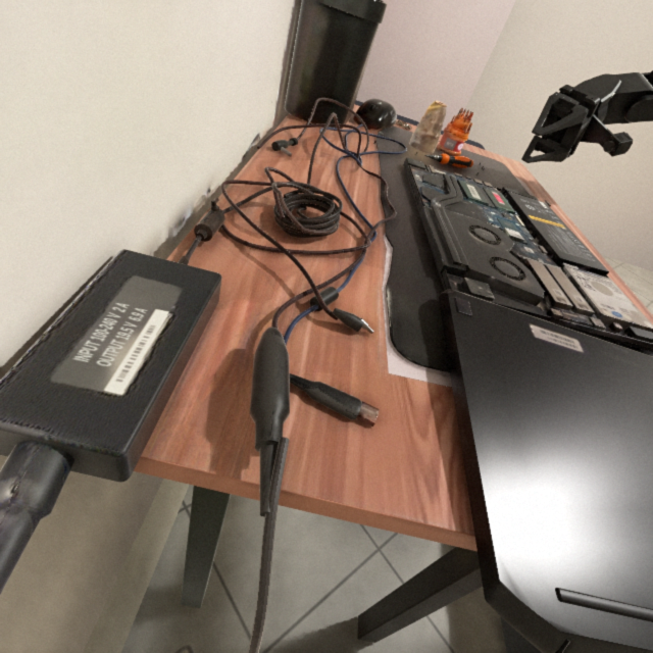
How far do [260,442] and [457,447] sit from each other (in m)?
0.135

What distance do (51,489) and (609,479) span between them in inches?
12.34

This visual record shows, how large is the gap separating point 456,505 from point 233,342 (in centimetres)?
17.3

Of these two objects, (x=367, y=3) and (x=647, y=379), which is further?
(x=367, y=3)

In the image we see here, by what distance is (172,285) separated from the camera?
0.827 ft

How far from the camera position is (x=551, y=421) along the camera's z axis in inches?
10.77

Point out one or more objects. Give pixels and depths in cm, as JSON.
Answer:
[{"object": "black power brick", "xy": [112, 325], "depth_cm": 21.5}, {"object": "dark grey cable", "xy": [281, 456], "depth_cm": 18.8}, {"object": "black computer mouse", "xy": [386, 117], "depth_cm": 77.9}]

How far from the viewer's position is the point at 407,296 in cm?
36.5

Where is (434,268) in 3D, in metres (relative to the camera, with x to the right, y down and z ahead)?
(0.116, -0.062, 0.419)

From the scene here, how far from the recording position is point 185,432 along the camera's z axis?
0.210 meters

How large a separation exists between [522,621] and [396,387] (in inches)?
5.59

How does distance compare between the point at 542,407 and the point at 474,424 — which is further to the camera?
the point at 542,407

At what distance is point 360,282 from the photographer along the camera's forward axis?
1.200ft

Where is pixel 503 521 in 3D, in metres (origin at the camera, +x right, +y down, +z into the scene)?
(0.095, 0.105, 0.209)

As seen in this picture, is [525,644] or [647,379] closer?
[647,379]

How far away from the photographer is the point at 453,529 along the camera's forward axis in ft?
0.698

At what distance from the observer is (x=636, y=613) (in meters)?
0.195

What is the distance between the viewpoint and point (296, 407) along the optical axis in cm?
24.2
